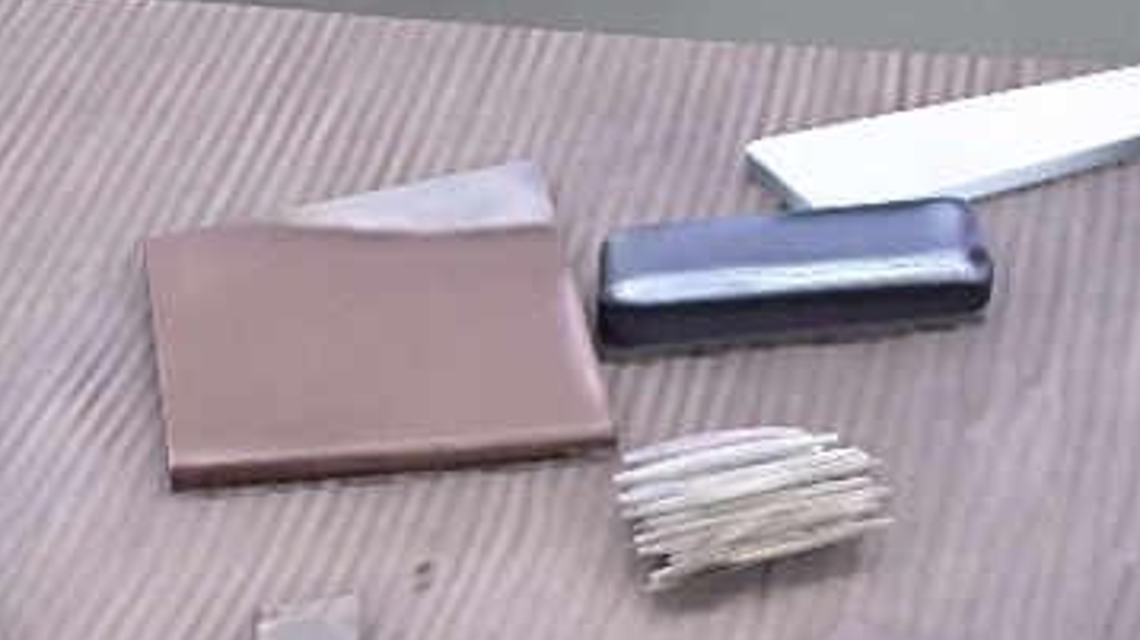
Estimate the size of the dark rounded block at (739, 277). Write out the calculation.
Actual span ≈ 14.5 cm
Opposite edges: (599, 290), (989, 254)
Apparent span = √((989 − 599)² + (290 − 254)²) = 392 px
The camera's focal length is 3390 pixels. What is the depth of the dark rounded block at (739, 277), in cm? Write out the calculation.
Depth = focal length × actual span / apparent span = 3390 × 14.5 / 392 = 125.4 cm
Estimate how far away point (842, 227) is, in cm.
125.2
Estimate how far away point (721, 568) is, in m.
1.094
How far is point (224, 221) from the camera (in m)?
1.306
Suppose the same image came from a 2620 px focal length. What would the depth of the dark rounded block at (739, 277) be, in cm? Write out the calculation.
Depth = focal length × actual span / apparent span = 2620 × 14.5 / 392 = 96.9 cm
